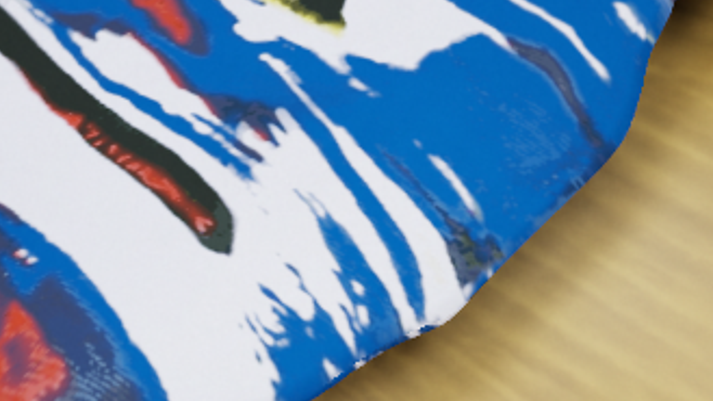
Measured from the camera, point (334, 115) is 10 inches away.
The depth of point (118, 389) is 8 inches.
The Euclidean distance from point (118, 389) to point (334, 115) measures 3 inches.
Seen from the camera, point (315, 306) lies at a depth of 9 inches.
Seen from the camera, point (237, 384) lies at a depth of 8 inches.
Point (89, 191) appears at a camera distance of 10 inches.
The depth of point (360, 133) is 9 inches.
